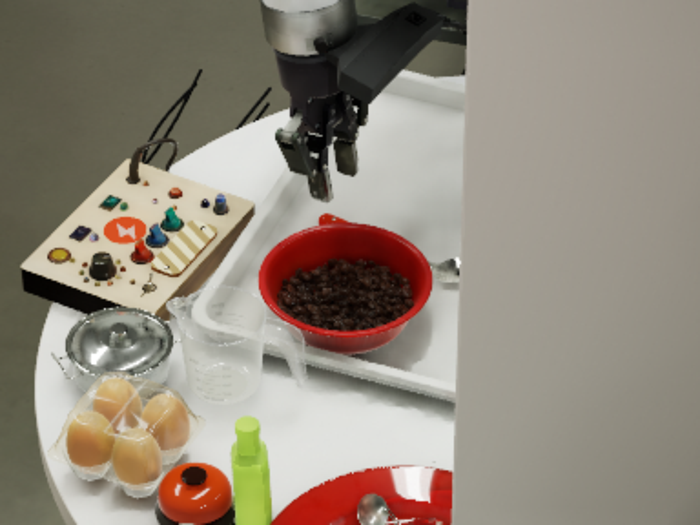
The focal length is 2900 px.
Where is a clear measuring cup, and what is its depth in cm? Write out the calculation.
Pixel: (230, 367)
Edges: (182, 354), (294, 328)
Size in pixels = sqrt((294 - 182)**2 + (354 - 328)**2) = 115 px
True size ~ 10.5 cm
Distance = focal length * true size / size in pixels = 2900 * 10.5 / 115 = 264.8 cm
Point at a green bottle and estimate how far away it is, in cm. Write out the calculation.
Pixel: (252, 471)
Edges: (231, 471), (269, 469)
Size in pixels = sqrt((269 - 231)**2 + (471 - 469)**2) = 38 px
True size ~ 3.2 cm
Distance = focal length * true size / size in pixels = 2900 * 3.2 / 38 = 244.2 cm
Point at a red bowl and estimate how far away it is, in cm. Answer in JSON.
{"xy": [301, 254], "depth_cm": 277.2}
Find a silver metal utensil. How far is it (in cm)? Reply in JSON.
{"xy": [367, 514], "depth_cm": 255.0}
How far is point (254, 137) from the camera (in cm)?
298.4
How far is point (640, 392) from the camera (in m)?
1.264
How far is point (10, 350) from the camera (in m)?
3.827
